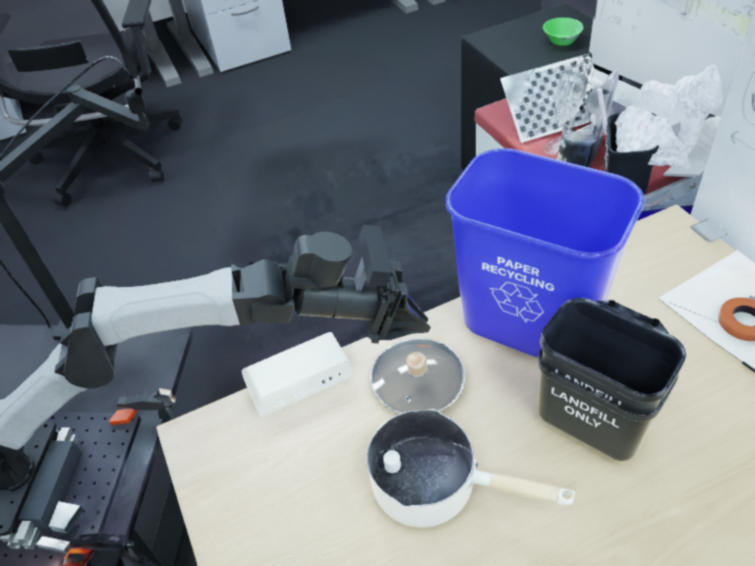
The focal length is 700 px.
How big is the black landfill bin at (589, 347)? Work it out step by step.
Physical span ~ 19.3 cm
Edges: (551, 317), (674, 380)
Span in pixels = sqrt((674 - 551)**2 + (380 - 317)**2) = 138 px
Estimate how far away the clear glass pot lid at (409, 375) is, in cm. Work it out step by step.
Physical span ~ 16.8 cm
Edges: (370, 377), (464, 373)
Span in pixels = sqrt((464 - 370)**2 + (377 - 373)**2) = 94 px
Distance = focal length * physical span / span in pixels = 700 * 16.8 / 94 = 125.1 cm
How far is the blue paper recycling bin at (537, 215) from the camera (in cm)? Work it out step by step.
Physical span ~ 34.3 cm
Edges: (491, 339), (560, 161)
Span in pixels = sqrt((560 - 491)**2 + (339 - 161)**2) = 191 px
Distance = focal length * physical span / span in pixels = 700 * 34.3 / 191 = 125.7 cm
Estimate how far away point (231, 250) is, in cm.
265.0
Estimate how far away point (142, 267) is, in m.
2.623
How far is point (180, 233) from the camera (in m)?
2.740
